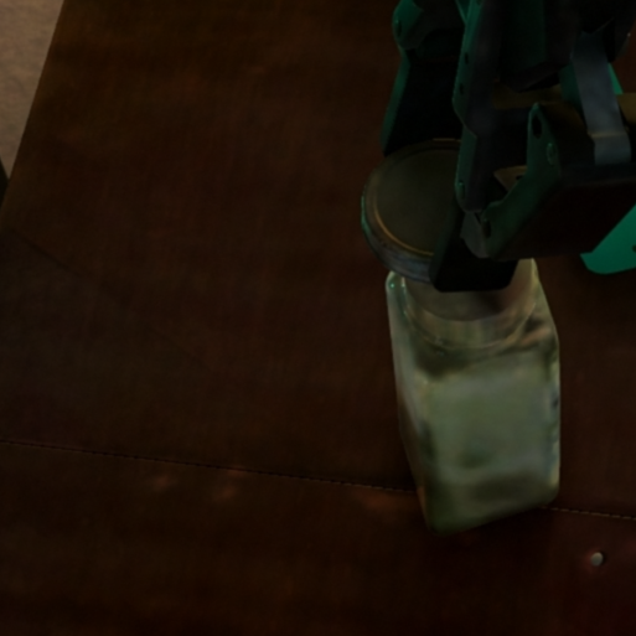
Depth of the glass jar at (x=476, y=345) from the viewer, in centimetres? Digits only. 85.7
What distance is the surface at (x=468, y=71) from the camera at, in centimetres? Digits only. 77.1
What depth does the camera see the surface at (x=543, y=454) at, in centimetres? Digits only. 90.9
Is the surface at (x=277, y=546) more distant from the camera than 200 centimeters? No.
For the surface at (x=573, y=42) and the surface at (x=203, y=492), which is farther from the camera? surface at (x=203, y=492)
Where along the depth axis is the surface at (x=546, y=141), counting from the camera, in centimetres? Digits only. 74.0
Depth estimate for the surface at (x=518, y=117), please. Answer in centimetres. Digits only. 77.9
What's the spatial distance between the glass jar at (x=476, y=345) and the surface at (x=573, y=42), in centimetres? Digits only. 13.8
